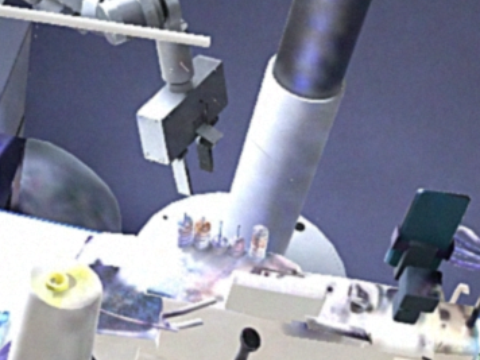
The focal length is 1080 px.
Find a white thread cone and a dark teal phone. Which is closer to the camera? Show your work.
White thread cone: pixel (55, 310), depth ≈ 111.9 cm
Dark teal phone: pixel (445, 208), depth ≈ 149.7 cm
Depths: 111.9 < 149.7
Closer: white thread cone
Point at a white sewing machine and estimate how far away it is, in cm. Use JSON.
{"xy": [204, 310], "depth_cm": 147.8}
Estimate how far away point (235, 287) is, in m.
1.43
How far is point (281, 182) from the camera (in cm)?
219.3
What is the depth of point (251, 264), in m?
1.55
